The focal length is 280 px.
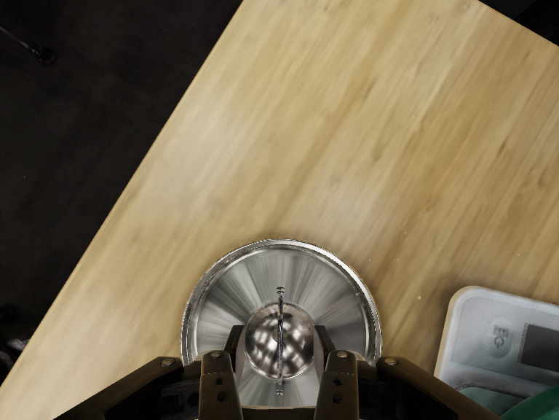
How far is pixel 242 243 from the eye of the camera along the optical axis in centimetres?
17.7

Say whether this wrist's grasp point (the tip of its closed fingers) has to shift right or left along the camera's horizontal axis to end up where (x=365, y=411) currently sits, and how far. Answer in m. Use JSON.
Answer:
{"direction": "right", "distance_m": 0.033}

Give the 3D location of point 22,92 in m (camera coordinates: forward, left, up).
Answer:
(1.000, 0.912, 0.414)

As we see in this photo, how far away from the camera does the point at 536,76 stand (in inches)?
7.15

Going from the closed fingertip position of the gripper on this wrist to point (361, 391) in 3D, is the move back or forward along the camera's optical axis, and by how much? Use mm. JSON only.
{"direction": "back", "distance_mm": 54}

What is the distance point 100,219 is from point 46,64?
589mm

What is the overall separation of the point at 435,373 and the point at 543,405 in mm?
45

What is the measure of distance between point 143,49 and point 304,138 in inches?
43.30

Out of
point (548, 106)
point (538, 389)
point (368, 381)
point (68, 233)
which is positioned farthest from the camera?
point (68, 233)

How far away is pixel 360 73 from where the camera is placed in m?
0.182

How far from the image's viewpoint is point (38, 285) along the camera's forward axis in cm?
97.0

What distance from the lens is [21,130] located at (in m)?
0.994

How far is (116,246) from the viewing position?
17.8cm

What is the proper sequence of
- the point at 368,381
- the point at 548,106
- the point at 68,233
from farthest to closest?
the point at 68,233 > the point at 548,106 > the point at 368,381

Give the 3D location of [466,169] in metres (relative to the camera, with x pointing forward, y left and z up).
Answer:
(0.179, -0.118, 0.026)

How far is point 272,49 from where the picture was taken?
7.20 inches

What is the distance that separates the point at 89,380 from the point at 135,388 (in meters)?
0.113

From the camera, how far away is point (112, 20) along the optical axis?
3.318 ft

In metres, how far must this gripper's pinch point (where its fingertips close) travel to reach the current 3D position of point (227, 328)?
0.032

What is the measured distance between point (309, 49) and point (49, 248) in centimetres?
116.0

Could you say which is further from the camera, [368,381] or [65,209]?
[65,209]

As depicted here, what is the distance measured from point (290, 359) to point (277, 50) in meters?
0.193

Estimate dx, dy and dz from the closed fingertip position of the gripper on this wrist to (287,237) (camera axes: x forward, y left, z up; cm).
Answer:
(1.3, -0.5, 5.9)

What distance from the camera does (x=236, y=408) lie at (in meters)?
0.078

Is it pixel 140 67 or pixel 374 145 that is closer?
pixel 374 145

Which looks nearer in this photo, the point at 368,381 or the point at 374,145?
the point at 368,381

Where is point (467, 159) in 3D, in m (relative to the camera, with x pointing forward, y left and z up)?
(0.179, -0.119, 0.032)
